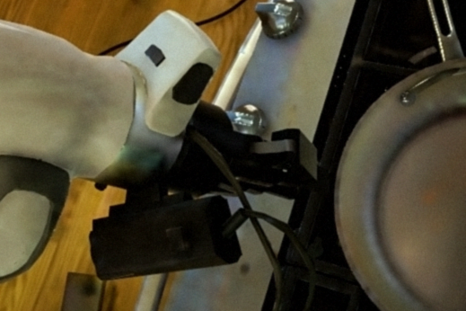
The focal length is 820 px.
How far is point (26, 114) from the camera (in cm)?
49.6
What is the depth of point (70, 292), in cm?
168.1
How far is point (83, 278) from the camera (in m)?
1.685
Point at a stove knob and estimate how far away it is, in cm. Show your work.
Position in the image: (278, 13)
Edges: (261, 22), (303, 14)
Size in pixels = sqrt((303 - 261)^2 + (22 - 14)^2) = 43 px
Physical size: about 4.4 cm
Depth = focal length * physical size / size in pixels = 820 * 4.4 / 43 = 83.9 cm
